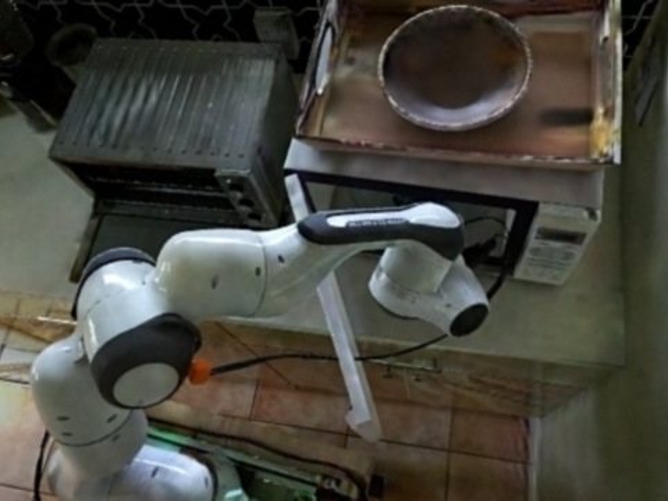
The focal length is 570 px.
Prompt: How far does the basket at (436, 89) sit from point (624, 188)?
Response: 49.8 cm.

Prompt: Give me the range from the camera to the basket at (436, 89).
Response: 96.7 cm.

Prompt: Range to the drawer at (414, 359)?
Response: 129.0 cm.

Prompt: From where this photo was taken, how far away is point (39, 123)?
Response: 150.2 cm.

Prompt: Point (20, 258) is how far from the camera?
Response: 134.5 cm.

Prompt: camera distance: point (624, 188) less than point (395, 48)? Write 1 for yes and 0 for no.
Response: 0

